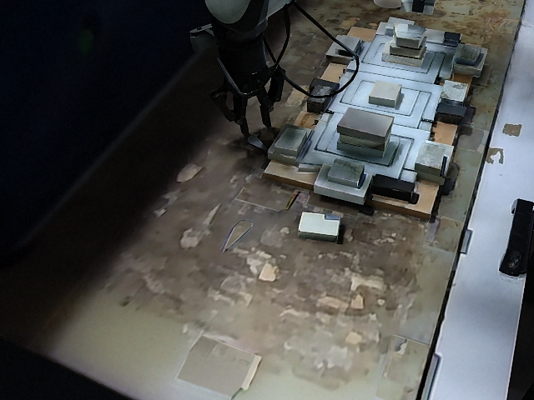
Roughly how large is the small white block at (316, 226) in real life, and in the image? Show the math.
Physical size ≈ 6.2 cm
Edges: (299, 224), (339, 229)
Apparent size = √((339 − 299)² + (229 − 224)²) = 40 px
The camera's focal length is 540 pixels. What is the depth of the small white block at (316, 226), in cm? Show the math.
Depth = focal length × physical size ÷ apparent size = 540 × 6.2 ÷ 40 = 83.7 cm
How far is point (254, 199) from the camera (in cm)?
91.8
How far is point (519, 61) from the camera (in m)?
1.147
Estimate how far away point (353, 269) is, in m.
0.806
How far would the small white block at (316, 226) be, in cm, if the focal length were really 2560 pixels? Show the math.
Depth = focal length × physical size ÷ apparent size = 2560 × 6.2 ÷ 40 = 396.8 cm
